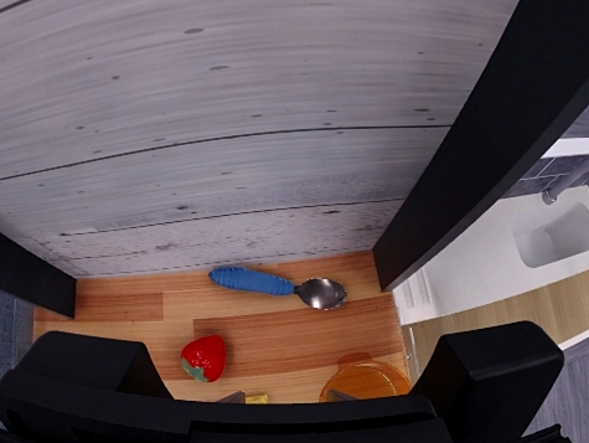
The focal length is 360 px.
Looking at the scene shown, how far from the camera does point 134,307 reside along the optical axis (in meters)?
0.34

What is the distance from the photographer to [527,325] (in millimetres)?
49

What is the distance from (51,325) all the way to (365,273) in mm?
347

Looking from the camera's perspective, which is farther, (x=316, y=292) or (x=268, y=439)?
(x=316, y=292)

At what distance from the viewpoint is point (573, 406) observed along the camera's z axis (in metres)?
0.80

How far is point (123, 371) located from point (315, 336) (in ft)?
1.01

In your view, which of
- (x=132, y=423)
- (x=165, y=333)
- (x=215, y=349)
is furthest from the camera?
(x=165, y=333)

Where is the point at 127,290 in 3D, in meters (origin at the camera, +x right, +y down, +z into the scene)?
(-0.175, 0.075, 0.341)

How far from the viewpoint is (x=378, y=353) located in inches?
12.93

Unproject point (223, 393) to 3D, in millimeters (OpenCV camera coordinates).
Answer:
(-65, 165, 307)

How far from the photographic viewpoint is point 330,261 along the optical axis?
0.36 metres

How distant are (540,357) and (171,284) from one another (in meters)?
0.35

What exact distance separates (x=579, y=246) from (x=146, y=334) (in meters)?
0.60

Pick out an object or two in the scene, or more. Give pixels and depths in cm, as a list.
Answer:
- red strawberry [202, 367]: 28.3 cm
- spoon [243, 281]: 33.6 cm

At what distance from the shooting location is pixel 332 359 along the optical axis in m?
0.33

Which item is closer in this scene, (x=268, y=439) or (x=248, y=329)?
(x=268, y=439)

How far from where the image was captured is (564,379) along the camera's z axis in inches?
33.16

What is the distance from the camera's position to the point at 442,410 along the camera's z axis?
0.05 meters
